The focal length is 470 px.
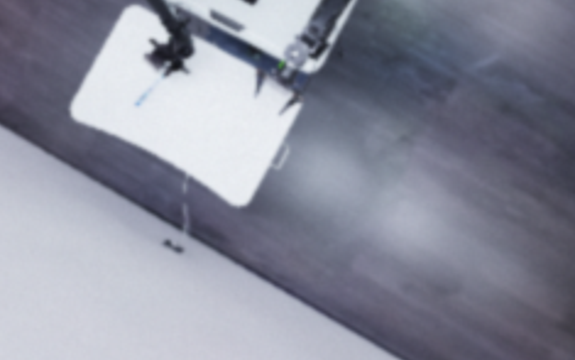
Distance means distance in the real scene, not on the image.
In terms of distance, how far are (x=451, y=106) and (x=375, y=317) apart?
110.4cm

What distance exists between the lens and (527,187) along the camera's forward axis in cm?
225.9

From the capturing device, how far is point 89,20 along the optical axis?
2.353 m

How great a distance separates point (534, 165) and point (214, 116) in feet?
5.274

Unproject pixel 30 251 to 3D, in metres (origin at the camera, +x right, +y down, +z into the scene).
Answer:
(-0.681, 0.186, 1.300)

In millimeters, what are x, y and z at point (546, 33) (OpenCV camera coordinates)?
(1308, -738, 2241)

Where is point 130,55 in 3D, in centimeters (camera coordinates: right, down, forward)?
(-55.2, -44.8, 167.6)

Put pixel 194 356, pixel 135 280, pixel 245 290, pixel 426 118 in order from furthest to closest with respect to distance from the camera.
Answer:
1. pixel 426 118
2. pixel 245 290
3. pixel 135 280
4. pixel 194 356

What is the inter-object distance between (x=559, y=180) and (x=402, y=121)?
82.8cm

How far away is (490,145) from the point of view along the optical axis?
2.265 m

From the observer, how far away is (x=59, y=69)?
2.364 m

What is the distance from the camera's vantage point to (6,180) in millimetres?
1692

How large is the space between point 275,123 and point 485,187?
47.96 inches

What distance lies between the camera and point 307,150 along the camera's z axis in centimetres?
231.0

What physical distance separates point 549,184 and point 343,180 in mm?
1019

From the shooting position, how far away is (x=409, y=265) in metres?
2.295

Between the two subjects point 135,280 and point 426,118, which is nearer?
point 135,280

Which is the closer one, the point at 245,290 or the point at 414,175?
the point at 245,290

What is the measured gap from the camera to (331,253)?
2313mm

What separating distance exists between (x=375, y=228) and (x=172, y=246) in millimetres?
965

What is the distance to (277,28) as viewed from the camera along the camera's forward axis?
5.154 feet

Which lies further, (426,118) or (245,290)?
(426,118)

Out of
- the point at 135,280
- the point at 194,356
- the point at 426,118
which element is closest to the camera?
the point at 194,356
